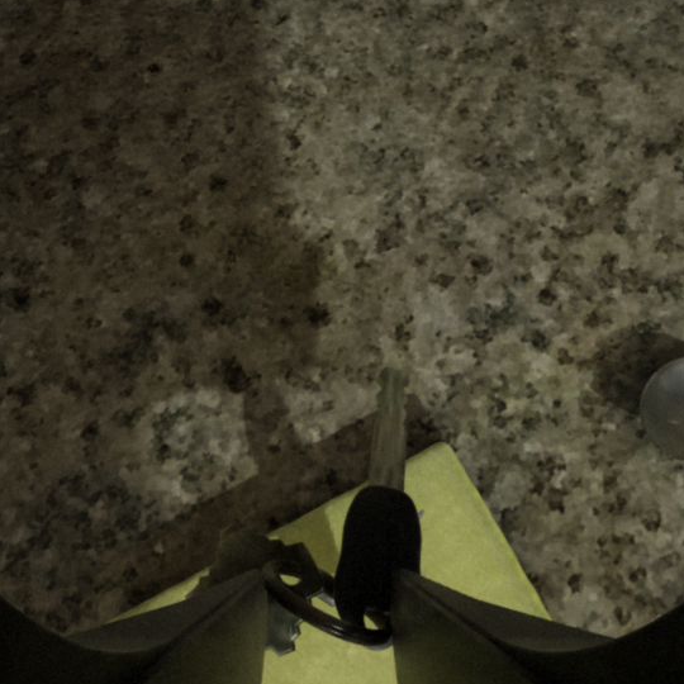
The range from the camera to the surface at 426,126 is 25 cm.
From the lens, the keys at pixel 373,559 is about 13 cm away.
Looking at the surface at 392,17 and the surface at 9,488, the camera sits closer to the surface at 9,488.
